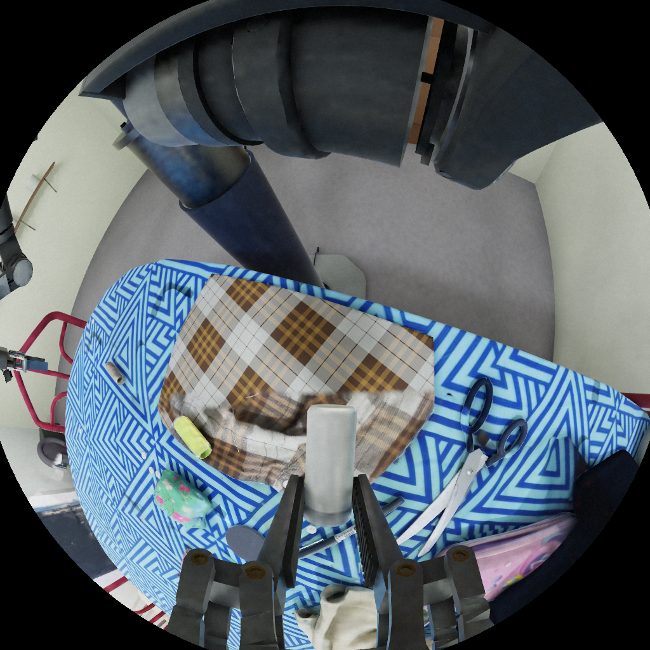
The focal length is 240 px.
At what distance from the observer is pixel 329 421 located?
0.106 meters

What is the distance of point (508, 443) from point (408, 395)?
13.6 centimetres

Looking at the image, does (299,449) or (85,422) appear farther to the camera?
(85,422)

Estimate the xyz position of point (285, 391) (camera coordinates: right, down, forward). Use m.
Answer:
(-0.042, 0.070, 0.241)

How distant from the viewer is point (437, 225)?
3.561ft

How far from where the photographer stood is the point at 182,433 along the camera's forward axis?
0.222m

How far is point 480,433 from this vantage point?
192 millimetres

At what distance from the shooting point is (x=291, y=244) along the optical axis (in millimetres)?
578

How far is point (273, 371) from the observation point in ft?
0.807

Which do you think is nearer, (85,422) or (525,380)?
(525,380)

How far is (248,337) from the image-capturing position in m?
0.255

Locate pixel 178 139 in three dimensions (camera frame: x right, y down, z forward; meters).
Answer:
(-0.064, -0.081, 0.067)

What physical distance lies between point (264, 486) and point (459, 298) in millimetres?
1068

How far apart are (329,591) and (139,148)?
63.4cm

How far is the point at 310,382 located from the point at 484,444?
0.199 meters

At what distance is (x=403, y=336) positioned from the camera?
229mm

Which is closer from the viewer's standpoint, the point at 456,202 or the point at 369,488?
the point at 369,488
